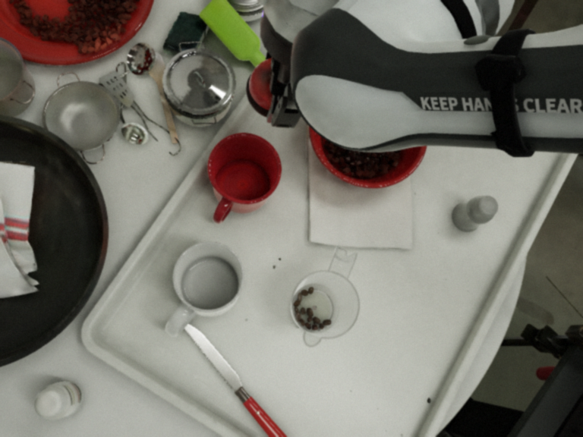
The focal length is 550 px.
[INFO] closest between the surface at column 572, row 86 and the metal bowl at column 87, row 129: the surface at column 572, row 86
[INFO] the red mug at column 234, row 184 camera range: 0.760 m
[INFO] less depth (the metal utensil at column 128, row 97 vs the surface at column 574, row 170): the metal utensil at column 128, row 97
